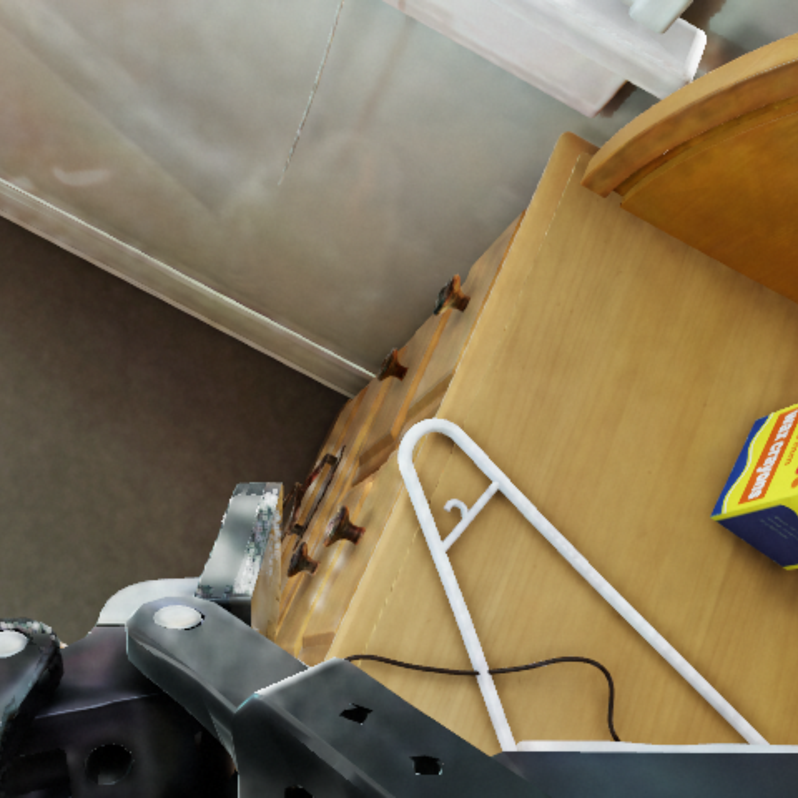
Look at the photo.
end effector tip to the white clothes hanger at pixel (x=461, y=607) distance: 377 millimetres
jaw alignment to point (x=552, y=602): right by 81 millimetres and down by 216 millimetres
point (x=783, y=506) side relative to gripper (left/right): right
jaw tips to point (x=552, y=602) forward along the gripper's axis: 332 millimetres
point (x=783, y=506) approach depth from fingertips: 329 millimetres
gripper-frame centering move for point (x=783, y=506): right by 199 millimetres and down by 156 millimetres
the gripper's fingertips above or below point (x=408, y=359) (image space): below
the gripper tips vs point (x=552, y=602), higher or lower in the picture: higher
